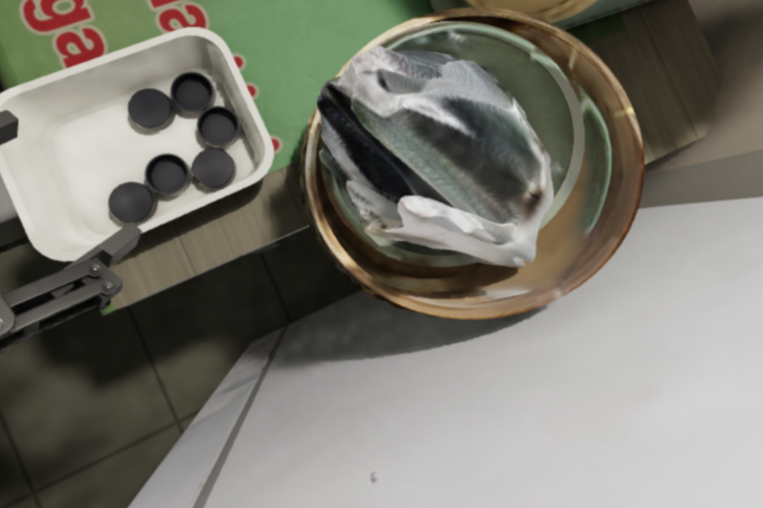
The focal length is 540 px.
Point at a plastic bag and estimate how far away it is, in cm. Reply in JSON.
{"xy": [449, 165], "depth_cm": 32.3}
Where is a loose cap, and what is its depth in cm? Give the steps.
Pixel: (221, 173)
Edges: (198, 153), (229, 184)
Apparent size = √((229 − 198)² + (184 − 153)²) = 44 px
Physical size ≈ 4.2 cm
Depth = focal length × physical size ÷ apparent size = 540 × 4.2 ÷ 44 = 51.5 cm
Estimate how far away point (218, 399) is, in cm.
74.0
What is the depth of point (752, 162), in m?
0.572
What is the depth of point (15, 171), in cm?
46.7
